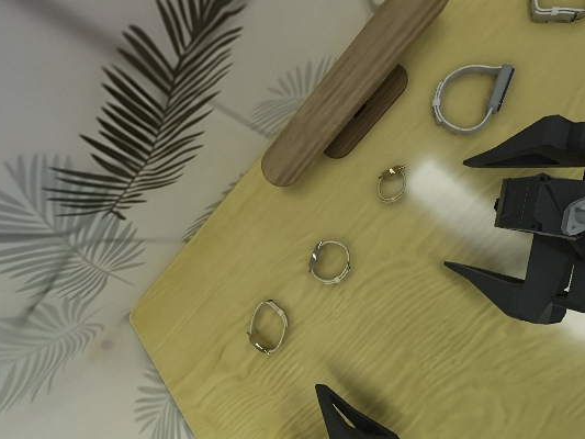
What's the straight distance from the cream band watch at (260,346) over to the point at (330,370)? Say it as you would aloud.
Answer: Ninety-one millimetres
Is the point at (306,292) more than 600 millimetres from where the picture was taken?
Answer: No
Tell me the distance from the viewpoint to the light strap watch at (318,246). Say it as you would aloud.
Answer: Three hundred ninety-one millimetres
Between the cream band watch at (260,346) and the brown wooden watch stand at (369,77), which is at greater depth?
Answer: The cream band watch
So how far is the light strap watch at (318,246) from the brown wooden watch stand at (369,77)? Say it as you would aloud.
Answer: One hundred ninety-two millimetres
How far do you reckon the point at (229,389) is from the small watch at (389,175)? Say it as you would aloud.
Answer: Three hundred sixty-three millimetres
